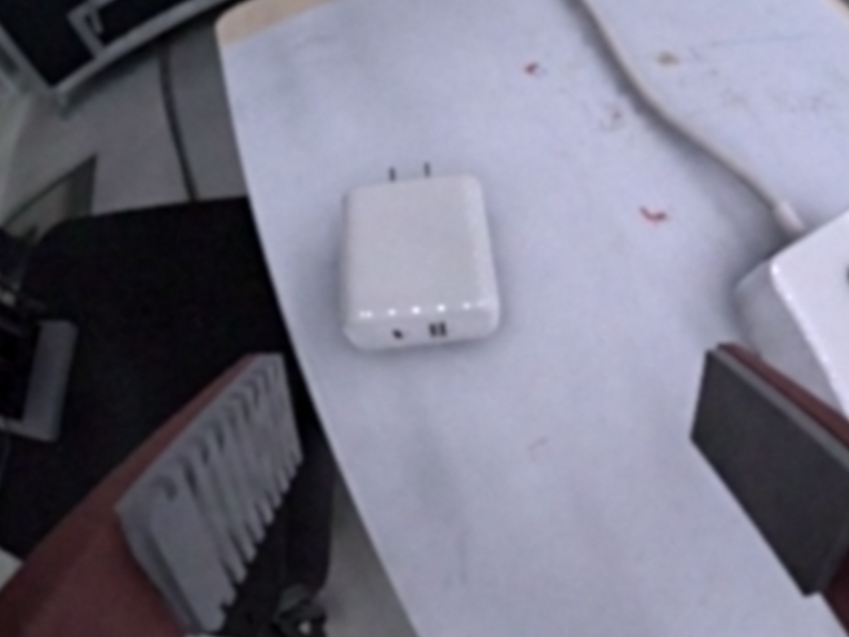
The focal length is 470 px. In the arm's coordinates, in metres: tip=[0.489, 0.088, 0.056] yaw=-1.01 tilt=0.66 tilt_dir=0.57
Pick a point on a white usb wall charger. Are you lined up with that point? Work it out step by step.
White usb wall charger: pixel (448, 289)
Spot straight below the gripper: (486, 446)
Offset right in the picture ≈ -0.010 m
Offset up in the picture ≈ 0.042 m
Picture right, in the arm's axes = (cos(yaw), sin(yaw)) = (cos(-1.01), sin(-1.01)) = (0.532, -0.847)
Picture up, in the arm's axes = (-sin(yaw), cos(yaw)) = (0.847, 0.532)
Move = offset right × picture right + offset up × picture up = -0.010 × (0.532, -0.847) + 0.042 × (0.847, 0.532) = (0.030, 0.031) m
Target = tip + move = (0.489, 0.088) + (0.030, 0.031) = (0.519, 0.119) m
Distance to move = √(0.030² + 0.031²) = 0.043 m
Lined up (within 0.02 m)? 0.043 ≥ 0.02, so no
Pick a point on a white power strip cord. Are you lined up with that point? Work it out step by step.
White power strip cord: pixel (715, 152)
Spot straight below the gripper: (486, 446)
Offset right in the picture ≈ 0.102 m
Offset up in the picture ≈ 0.114 m
Picture right, in the arm's axes = (cos(yaw), sin(yaw)) = (cos(-1.01), sin(-1.01)) = (0.532, -0.847)
Picture up, in the arm's axes = (-sin(yaw), cos(yaw)) = (0.847, 0.532)
Move = offset right × picture right + offset up × picture up = 0.102 × (0.532, -0.847) + 0.114 × (0.847, 0.532) = (0.151, -0.026) m
Target = tip + move = (0.489, 0.088) + (0.151, -0.026) = (0.640, 0.062) m
Distance to move = √(0.151² + (-0.026)²) = 0.153 m
Lined up (within 0.02 m)? 0.153 ≥ 0.02, so no
